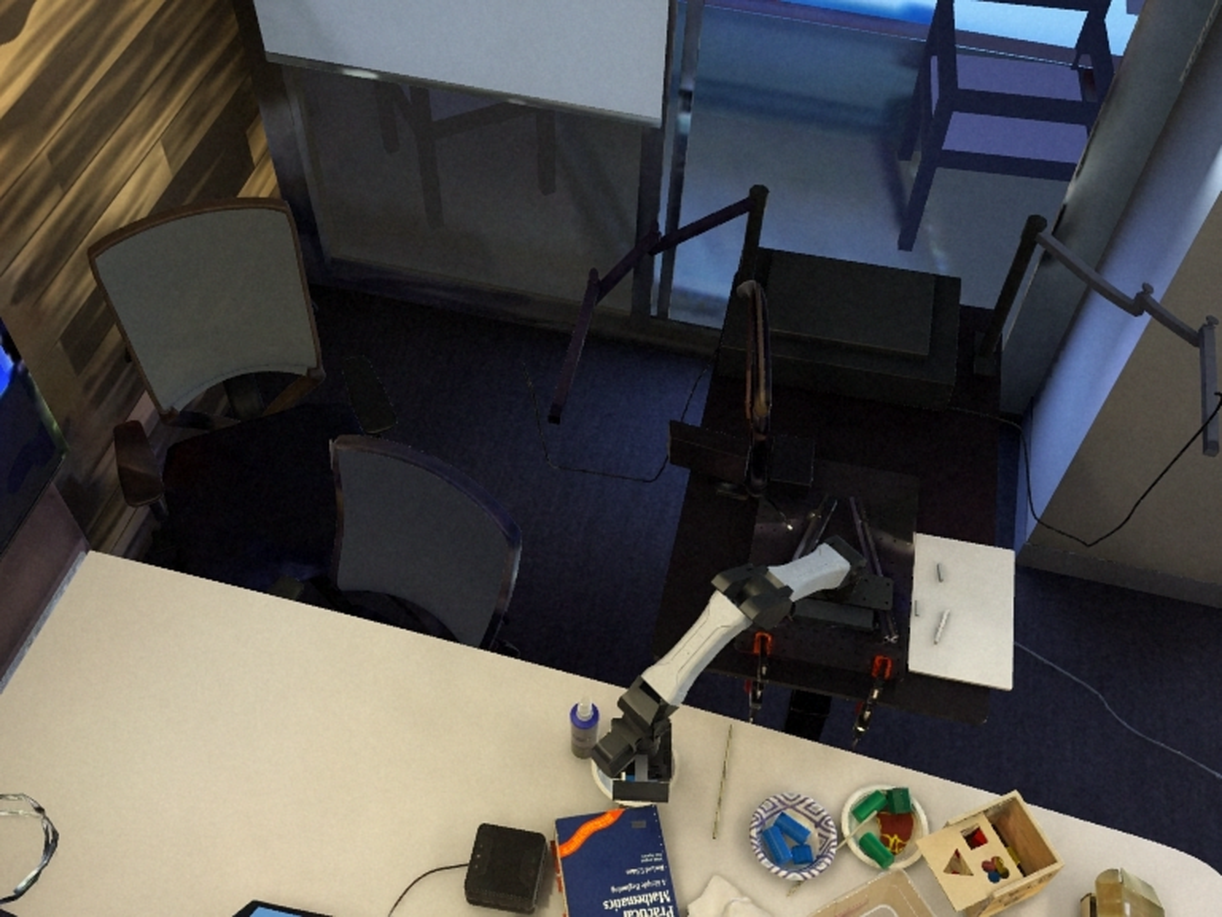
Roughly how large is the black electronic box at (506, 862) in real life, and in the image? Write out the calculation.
Actual span ≈ 13.1 cm
Edge pixels: (497, 908), (514, 827)
Span in the image = √((514 − 497)² + (908 − 827)²) = 83 px
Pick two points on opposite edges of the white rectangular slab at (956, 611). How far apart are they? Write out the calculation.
Actual span ≈ 18.8 cm
Edge pixels: (910, 608), (1013, 615)
Span in the image = √((1013 − 910)² + (615 − 608)²) = 103 px
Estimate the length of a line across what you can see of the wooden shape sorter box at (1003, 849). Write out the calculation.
Actual span ≈ 20.2 cm
Edge pixels: (941, 886), (1042, 827)
Span in the image = √((1042 − 941)² + (886 − 827)²) = 117 px
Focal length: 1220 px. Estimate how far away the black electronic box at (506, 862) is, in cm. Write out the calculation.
Depth = focal length × actual span ÷ span in the image = 1220 × 13.1 ÷ 83 = 192.6 cm
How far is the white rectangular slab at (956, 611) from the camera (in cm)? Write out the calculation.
Depth = focal length × actual span ÷ span in the image = 1220 × 18.8 ÷ 103 = 222.7 cm
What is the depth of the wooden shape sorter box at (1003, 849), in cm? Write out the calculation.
Depth = focal length × actual span ÷ span in the image = 1220 × 20.2 ÷ 117 = 210.6 cm
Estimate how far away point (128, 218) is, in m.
2.914
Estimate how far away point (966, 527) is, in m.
2.361
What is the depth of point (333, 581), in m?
2.676
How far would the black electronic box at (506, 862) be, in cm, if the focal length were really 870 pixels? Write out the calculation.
Depth = focal length × actual span ÷ span in the image = 870 × 13.1 ÷ 83 = 137.3 cm
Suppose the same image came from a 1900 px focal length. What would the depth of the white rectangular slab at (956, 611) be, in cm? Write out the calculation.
Depth = focal length × actual span ÷ span in the image = 1900 × 18.8 ÷ 103 = 346.8 cm
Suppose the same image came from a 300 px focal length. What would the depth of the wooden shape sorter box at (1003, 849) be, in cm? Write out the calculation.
Depth = focal length × actual span ÷ span in the image = 300 × 20.2 ÷ 117 = 51.8 cm
